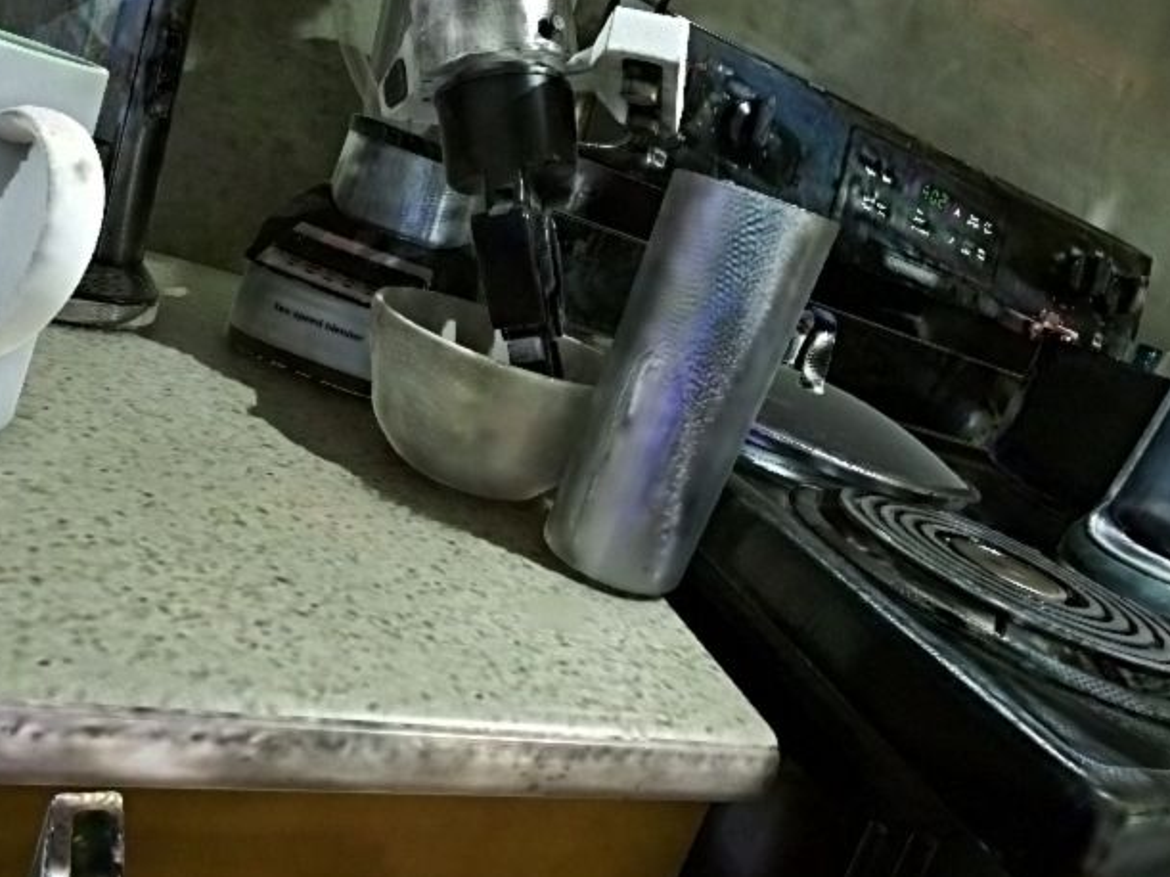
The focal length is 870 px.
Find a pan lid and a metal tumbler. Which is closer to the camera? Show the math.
Pan lid: at (814, 424), depth ≈ 55.0 cm
Metal tumbler: at (671, 433), depth ≈ 38.5 cm
Compare the depths: 38.5 < 55.0
Answer: metal tumbler
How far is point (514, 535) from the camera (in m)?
0.433
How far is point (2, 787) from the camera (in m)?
0.264
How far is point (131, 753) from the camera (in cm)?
23.5
